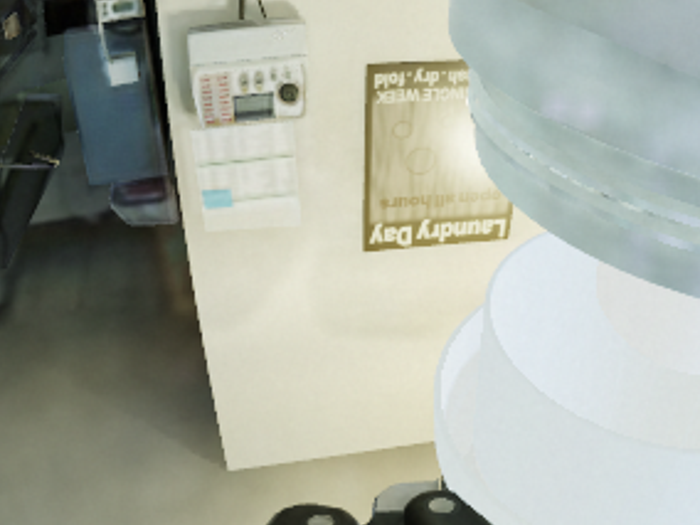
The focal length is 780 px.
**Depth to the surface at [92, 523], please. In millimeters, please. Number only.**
1669

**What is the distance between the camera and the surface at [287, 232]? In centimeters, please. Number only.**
142.0

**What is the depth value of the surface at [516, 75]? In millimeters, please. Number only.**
76

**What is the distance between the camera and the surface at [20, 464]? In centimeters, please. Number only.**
181.4

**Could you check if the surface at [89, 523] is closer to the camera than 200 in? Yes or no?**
yes

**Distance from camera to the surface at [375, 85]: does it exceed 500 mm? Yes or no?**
yes

